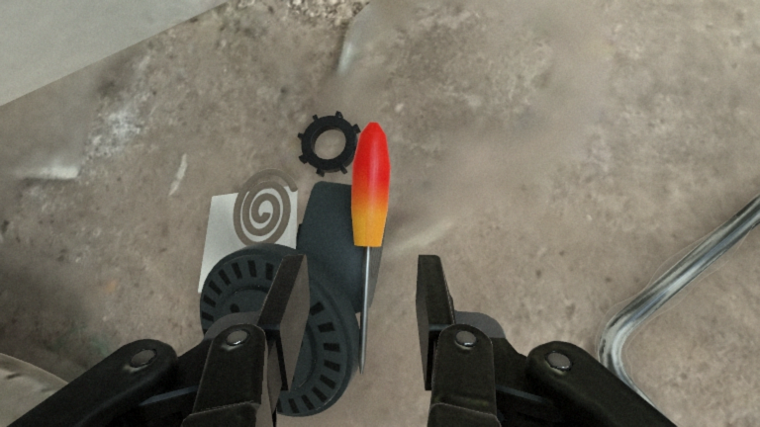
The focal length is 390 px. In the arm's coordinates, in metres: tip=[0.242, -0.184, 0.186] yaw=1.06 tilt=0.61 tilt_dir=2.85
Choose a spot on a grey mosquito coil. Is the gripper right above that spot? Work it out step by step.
Grey mosquito coil: at (281, 173)
Going straight down, the gripper lands at: (405, 281)
Error right in the image ≈ -0.084 m
Error up in the image ≈ 0.077 m
Image right, in the arm's axes = (cos(yaw), sin(yaw)) = (cos(1.06), sin(1.06)) = (0.489, 0.872)
Image up, in the arm's axes = (-sin(yaw), cos(yaw)) = (-0.872, 0.489)
Move = error right · image right + error up · image up = -0.084 · (0.489, 0.872) + 0.077 · (-0.872, 0.489) = (-0.108, -0.036) m
Goal = tip + move = (0.242, -0.184) + (-0.108, -0.036) = (0.134, -0.220) m
Distance to move = √((-0.108)² + (-0.036)²) = 0.114 m
Lined up (within 0.02 m)? 0.114 ≥ 0.02, so no
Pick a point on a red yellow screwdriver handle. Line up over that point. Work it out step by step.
Red yellow screwdriver handle: at (364, 215)
Going straight down, the gripper lands at: (405, 281)
Error right in the image ≈ -0.017 m
Error up in the image ≈ 0.039 m
Image right, in the arm's axes = (cos(yaw), sin(yaw)) = (cos(1.06), sin(1.06)) = (0.489, 0.872)
Image up, in the arm's axes = (-sin(yaw), cos(yaw)) = (-0.872, 0.489)
Move = error right · image right + error up · image up = -0.017 · (0.489, 0.872) + 0.039 · (-0.872, 0.489) = (-0.042, 0.004) m
Goal = tip + move = (0.242, -0.184) + (-0.042, 0.004) = (0.200, -0.180) m
Distance to move = √((-0.042)² + 0.004²) = 0.042 m
Lined up to begin with (within 0.02 m)? 0.042 ≥ 0.02, so no
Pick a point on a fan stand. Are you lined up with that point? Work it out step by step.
Fan stand: at (714, 255)
Going straight down, the gripper lands at: (405, 281)
Error right in the image ≈ 0.199 m
Error up in the image ≈ 0.015 m
Image right, in the arm's axes = (cos(yaw), sin(yaw)) = (cos(1.06), sin(1.06)) = (0.489, 0.872)
Image up, in the arm's axes = (-sin(yaw), cos(yaw)) = (-0.872, 0.489)
Move = error right · image right + error up · image up = 0.199 · (0.489, 0.872) + 0.015 · (-0.872, 0.489) = (0.084, 0.181) m
Goal = tip + move = (0.242, -0.184) + (0.084, 0.181) = (0.326, -0.003) m
Distance to move = √(0.084² + 0.181²) = 0.200 m
Lined up (within 0.02 m)? 0.200 ≥ 0.02, so no
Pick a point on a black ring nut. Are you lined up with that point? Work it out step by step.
Black ring nut: at (342, 164)
Going straight down, the gripper lands at: (405, 281)
Error right in the image ≈ -0.046 m
Error up in the image ≈ 0.090 m
Image right, in the arm's axes = (cos(yaw), sin(yaw)) = (cos(1.06), sin(1.06)) = (0.489, 0.872)
Image up, in the arm's axes = (-sin(yaw), cos(yaw)) = (-0.872, 0.489)
Move = error right · image right + error up · image up = -0.046 · (0.489, 0.872) + 0.090 · (-0.872, 0.489) = (-0.101, 0.004) m
Goal = tip + move = (0.242, -0.184) + (-0.101, 0.004) = (0.141, -0.180) m
Distance to move = √((-0.101)² + 0.004²) = 0.101 m
Lined up (within 0.02 m)? 0.101 ≥ 0.02, so no
